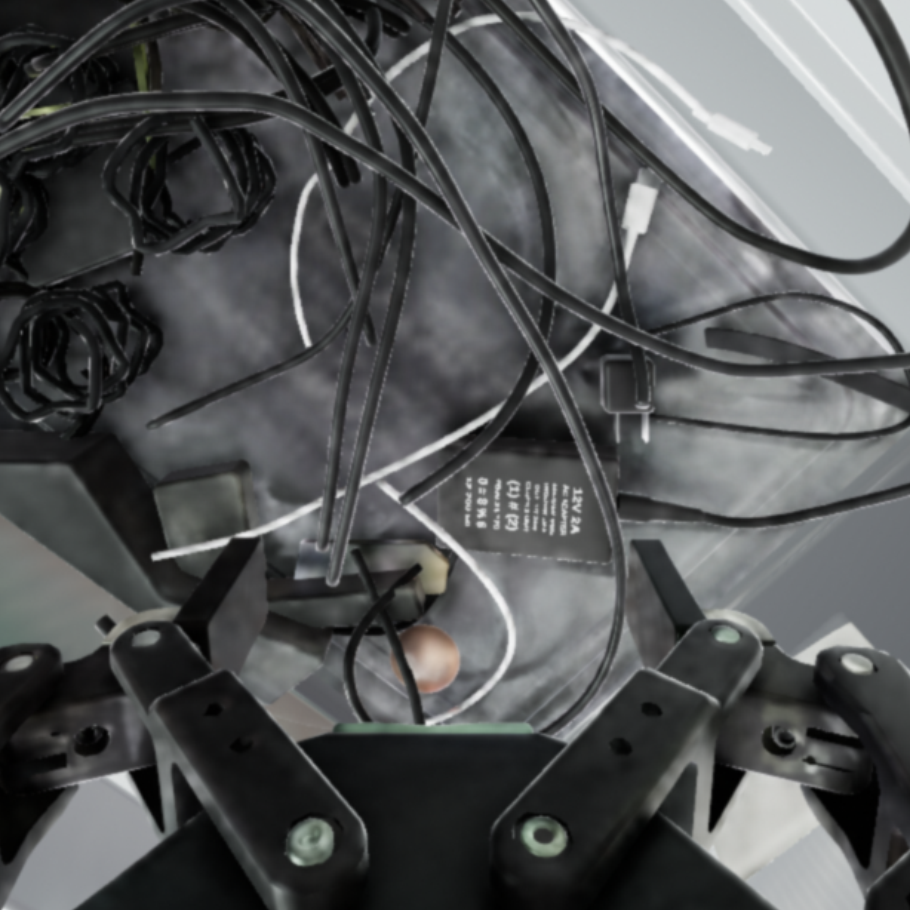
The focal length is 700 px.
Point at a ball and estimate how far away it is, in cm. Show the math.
Position in the image: (429, 660)
Edge pixels: (422, 624), (443, 687)
Apparent size = √((443 − 422)² + (687 − 624)²) = 66 px
Actual size ≈ 3.0 cm
Distance = focal length × actual size ÷ apparent size = 700 × 3.0 ÷ 66 = 31.8 cm
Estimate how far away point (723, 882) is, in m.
0.080
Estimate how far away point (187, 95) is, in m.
0.206
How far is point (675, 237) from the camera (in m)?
0.316
